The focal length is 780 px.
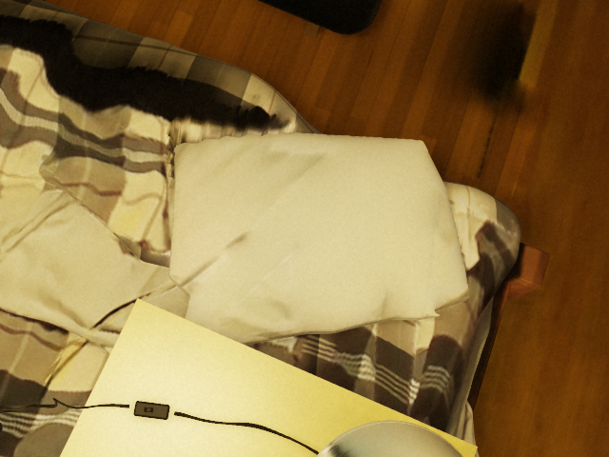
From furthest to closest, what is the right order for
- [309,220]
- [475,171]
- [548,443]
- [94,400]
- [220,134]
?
1. [475,171]
2. [548,443]
3. [220,134]
4. [309,220]
5. [94,400]

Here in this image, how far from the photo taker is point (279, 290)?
59.15 inches

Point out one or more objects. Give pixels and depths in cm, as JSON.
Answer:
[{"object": "white pillow", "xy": [326, 220], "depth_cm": 151.7}, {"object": "lamp power cord", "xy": [141, 411], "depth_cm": 109.5}]

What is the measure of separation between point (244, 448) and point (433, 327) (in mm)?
625

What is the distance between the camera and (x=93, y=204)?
5.223 ft

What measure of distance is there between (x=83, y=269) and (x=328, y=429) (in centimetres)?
67.4

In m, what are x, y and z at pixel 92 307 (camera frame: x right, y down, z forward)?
(-0.415, 0.154, 1.527)

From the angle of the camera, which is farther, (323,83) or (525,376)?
(323,83)

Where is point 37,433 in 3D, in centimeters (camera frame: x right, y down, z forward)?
(-50.6, 38.9, 147.6)

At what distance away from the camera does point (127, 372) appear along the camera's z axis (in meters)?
1.121

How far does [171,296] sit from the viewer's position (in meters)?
1.549

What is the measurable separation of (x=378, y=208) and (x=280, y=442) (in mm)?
574

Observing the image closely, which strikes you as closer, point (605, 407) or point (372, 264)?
point (372, 264)

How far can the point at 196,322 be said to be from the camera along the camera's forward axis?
1.503m

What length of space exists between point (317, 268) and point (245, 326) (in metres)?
0.179

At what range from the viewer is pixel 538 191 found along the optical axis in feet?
8.056

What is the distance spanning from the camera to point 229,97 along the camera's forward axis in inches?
63.20

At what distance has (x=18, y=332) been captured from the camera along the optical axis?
151.8 centimetres
